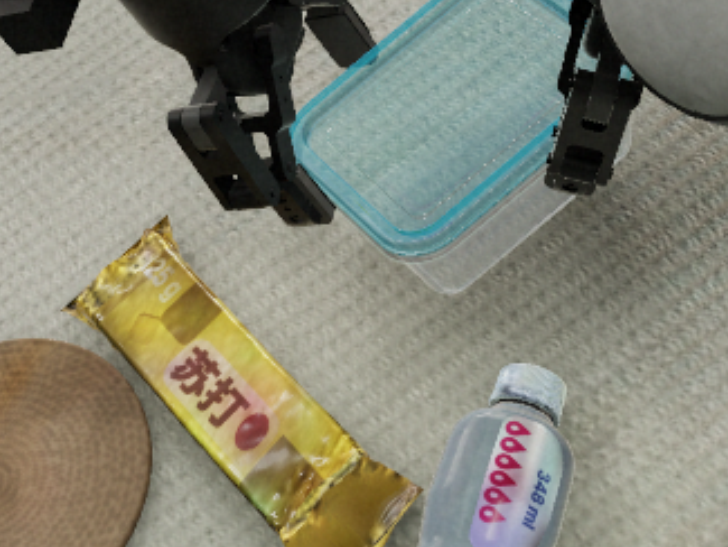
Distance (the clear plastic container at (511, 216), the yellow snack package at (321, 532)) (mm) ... 167
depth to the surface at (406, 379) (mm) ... 879
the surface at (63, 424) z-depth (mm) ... 911
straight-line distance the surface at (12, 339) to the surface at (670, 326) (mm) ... 325
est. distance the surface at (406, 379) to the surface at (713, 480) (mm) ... 147
